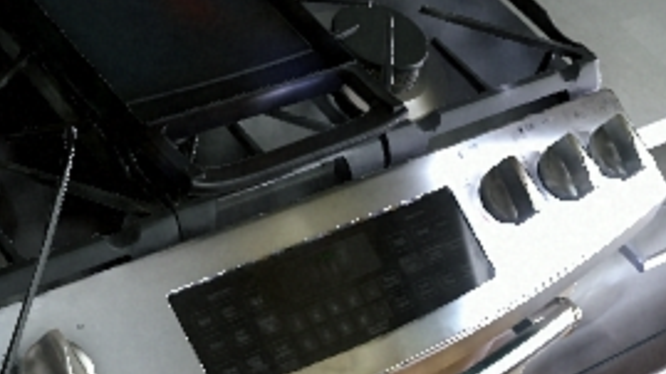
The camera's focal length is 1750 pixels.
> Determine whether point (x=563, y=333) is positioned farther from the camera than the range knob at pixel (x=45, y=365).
Yep.
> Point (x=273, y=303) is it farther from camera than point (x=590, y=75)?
Nope.
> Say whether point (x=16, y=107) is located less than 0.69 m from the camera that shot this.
Nope.
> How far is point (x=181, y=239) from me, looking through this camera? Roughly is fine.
1.3 m.
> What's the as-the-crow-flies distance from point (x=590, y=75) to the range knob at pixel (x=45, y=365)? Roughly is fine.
0.6 m.
